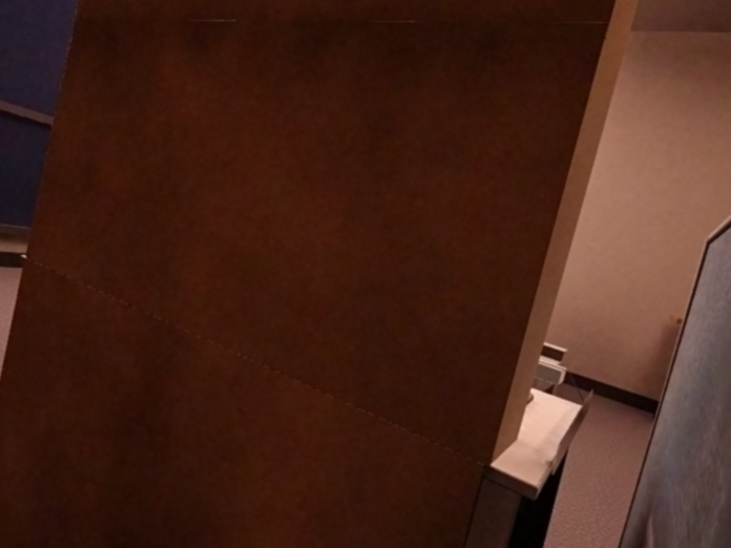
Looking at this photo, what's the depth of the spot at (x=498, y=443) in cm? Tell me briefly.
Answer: About 34.2 centimeters from the camera.
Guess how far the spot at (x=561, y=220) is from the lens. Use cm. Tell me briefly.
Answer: About 34.4 centimeters.
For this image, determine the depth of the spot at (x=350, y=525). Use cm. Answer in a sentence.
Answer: I'd say 38.3 centimeters.
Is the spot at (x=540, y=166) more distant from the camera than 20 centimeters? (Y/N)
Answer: Y.
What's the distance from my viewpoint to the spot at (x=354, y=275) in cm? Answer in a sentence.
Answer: The spot at (x=354, y=275) sits about 39.2 centimeters away.
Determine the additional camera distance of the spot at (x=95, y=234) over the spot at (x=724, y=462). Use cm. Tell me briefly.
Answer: About 30.5 centimeters further away.
